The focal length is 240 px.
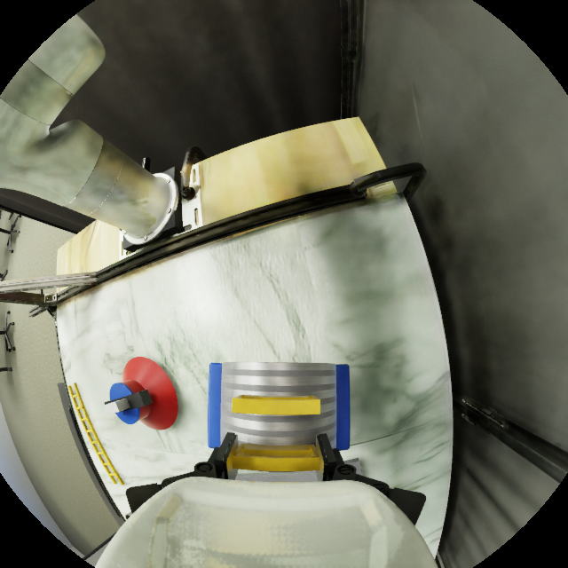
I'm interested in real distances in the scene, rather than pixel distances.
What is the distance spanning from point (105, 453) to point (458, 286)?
844 mm

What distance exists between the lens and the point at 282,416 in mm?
156

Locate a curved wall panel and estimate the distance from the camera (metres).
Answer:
(271, 422), 0.154 metres

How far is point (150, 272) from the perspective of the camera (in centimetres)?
33.4

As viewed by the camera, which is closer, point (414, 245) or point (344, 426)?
point (344, 426)

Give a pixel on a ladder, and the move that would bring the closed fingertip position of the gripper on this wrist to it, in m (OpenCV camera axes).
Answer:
(89, 422), offset (-0.426, 0.186, 0.182)

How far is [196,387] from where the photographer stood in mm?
299

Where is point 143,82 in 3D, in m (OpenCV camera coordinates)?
(-0.366, -0.525, 0.370)

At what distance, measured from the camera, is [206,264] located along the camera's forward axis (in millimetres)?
316

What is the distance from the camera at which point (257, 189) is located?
0.318 m

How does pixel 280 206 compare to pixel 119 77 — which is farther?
pixel 119 77

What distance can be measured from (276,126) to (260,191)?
53.2cm

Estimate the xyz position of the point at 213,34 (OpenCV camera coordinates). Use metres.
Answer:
(-0.159, -0.563, 0.295)

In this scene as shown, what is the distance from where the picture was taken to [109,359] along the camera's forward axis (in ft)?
1.098

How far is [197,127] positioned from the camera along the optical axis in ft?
1.985

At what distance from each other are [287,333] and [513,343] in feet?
1.175

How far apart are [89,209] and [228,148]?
68.3 centimetres

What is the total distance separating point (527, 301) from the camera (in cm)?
19.7
